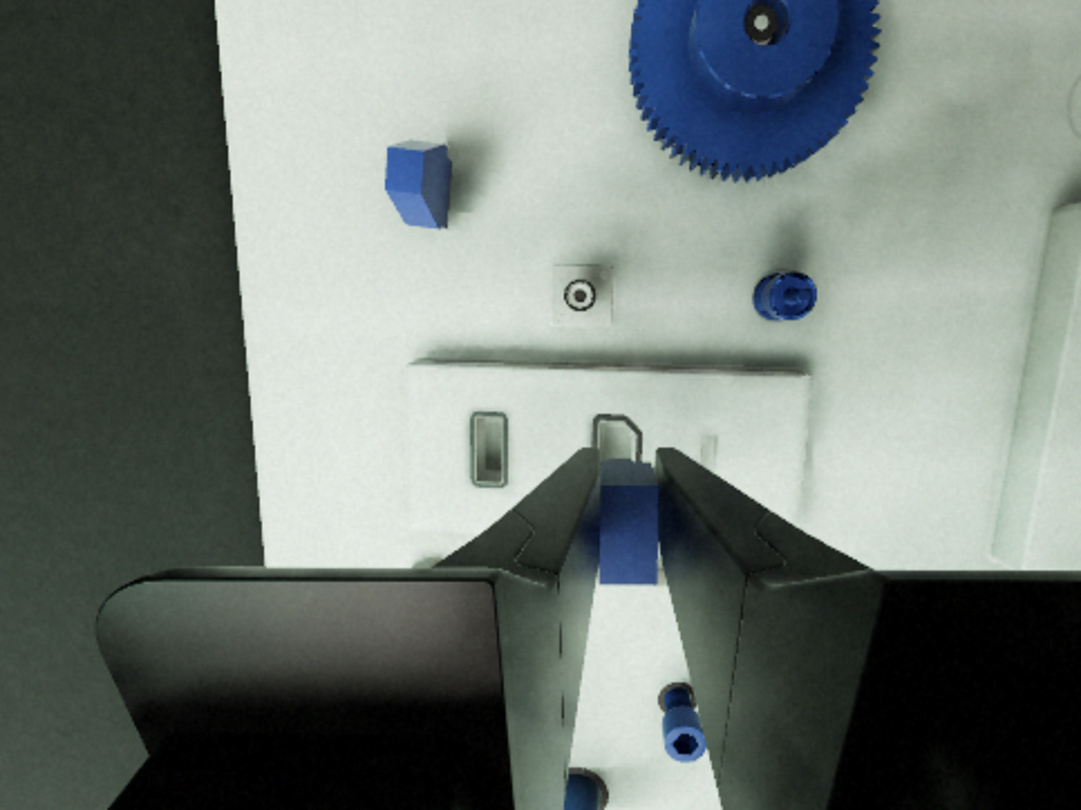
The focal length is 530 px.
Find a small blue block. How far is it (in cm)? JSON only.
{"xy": [424, 189], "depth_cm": 12.7}
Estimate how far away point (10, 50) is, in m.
0.152
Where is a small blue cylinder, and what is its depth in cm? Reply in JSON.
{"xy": [795, 305], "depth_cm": 14.2}
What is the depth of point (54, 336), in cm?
16.7
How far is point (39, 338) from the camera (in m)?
0.167
